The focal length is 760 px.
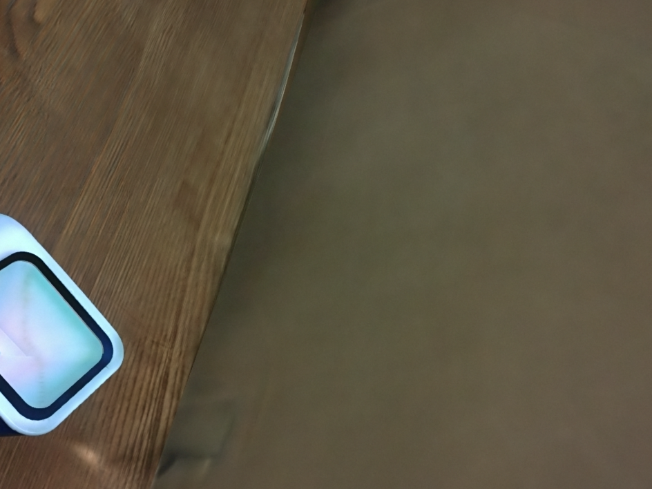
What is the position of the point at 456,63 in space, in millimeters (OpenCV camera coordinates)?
(122, -169, 706)

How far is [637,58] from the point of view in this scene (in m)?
0.584

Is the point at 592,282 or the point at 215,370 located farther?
the point at 215,370

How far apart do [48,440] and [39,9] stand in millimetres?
309

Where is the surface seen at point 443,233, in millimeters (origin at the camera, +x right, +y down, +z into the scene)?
(89, -8, 575)

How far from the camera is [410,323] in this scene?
0.533 meters

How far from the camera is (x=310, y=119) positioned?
784 mm

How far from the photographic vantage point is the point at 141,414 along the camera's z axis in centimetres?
56.9

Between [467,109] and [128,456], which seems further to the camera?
[467,109]

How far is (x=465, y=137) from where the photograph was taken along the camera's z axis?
0.634 m

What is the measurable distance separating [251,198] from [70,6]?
25.0 cm

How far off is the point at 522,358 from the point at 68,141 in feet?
1.163

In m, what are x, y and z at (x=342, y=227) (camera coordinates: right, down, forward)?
(0.014, -0.014, 0.645)

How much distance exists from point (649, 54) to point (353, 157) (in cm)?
26.1

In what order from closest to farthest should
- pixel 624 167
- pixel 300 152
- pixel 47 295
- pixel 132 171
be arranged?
pixel 47 295 → pixel 624 167 → pixel 132 171 → pixel 300 152

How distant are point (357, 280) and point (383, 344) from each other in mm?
74

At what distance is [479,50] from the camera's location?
27.52 inches

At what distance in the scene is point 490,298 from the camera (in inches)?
20.06

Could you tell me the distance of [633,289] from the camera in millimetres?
456

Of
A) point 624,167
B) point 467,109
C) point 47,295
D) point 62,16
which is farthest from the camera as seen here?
point 467,109

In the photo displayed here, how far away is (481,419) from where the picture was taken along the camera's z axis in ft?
1.487

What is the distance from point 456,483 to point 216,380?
0.234m
